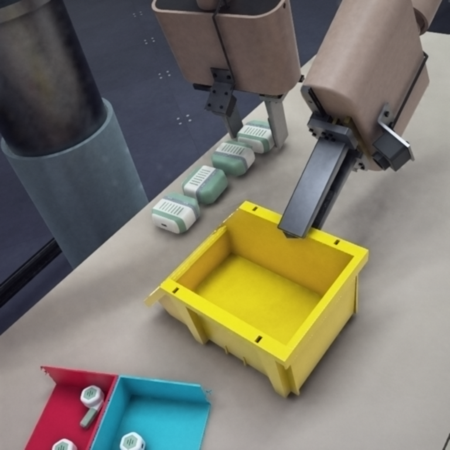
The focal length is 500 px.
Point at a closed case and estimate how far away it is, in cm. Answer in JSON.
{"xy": [235, 160], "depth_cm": 59.5}
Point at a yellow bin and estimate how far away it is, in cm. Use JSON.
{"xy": [293, 295], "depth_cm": 45.8}
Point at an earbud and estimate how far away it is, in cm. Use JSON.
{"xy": [93, 396], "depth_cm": 40.9}
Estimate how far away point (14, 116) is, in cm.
66.5
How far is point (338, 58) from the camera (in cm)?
36.8
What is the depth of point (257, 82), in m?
0.53
